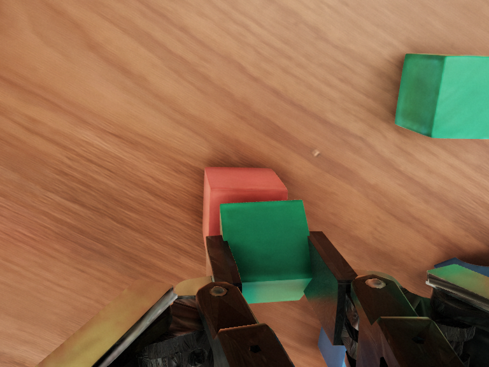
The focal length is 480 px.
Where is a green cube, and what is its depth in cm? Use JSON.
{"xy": [447, 103], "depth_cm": 16.7}
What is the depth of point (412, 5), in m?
0.19
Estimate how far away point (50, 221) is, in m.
0.20
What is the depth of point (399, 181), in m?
0.21
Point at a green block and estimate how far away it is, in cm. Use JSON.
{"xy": [253, 229], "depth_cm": 16.1}
